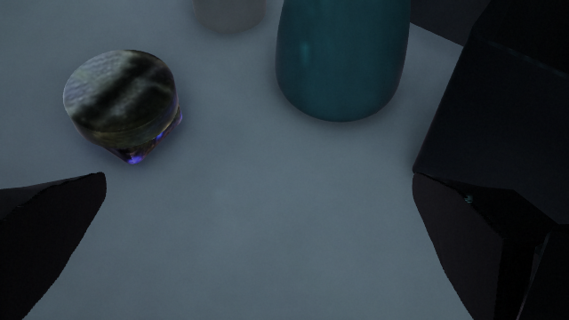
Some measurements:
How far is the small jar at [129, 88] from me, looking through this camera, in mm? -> Approximately 285 mm.
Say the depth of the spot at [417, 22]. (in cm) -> 34.7 cm or so.
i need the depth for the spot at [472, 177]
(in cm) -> The camera is 26.9 cm from the spot at [472, 177].
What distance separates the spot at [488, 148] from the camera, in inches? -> Estimated at 9.7 in.
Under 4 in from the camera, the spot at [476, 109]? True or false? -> false
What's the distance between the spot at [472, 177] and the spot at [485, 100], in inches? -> My estimate is 2.2 in.
